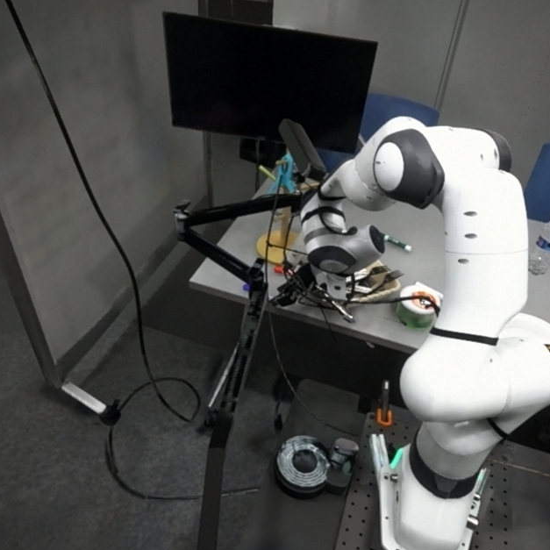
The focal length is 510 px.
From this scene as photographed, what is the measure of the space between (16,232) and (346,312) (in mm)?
1091

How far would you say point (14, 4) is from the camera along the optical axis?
51.56 inches

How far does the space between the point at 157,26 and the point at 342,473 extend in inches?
68.10

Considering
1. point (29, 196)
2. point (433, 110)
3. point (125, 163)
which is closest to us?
point (29, 196)

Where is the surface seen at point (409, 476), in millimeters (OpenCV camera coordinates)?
(233, 350, 892)

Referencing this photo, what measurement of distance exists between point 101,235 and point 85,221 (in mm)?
127

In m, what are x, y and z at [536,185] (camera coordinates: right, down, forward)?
(1.026, -0.352, 2.012)

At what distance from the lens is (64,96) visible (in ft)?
5.153

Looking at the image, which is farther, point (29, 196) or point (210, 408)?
point (210, 408)

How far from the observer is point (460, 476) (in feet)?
2.752

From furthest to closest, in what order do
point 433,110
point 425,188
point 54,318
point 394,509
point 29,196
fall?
point 433,110
point 54,318
point 29,196
point 394,509
point 425,188

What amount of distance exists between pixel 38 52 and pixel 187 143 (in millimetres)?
1043

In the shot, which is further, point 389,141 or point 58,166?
point 58,166

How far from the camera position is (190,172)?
8.404 feet

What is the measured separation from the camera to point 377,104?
86.95 inches

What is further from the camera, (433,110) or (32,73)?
(433,110)

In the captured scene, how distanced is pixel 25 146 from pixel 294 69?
82.7cm

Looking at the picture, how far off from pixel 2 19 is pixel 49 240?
66.4 centimetres

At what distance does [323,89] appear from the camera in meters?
1.605

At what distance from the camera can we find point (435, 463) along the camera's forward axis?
841mm

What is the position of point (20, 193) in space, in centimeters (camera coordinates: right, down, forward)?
(-74.7, -24.0, 150.6)

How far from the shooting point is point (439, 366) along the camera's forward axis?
2.301 ft

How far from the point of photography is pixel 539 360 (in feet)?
2.373
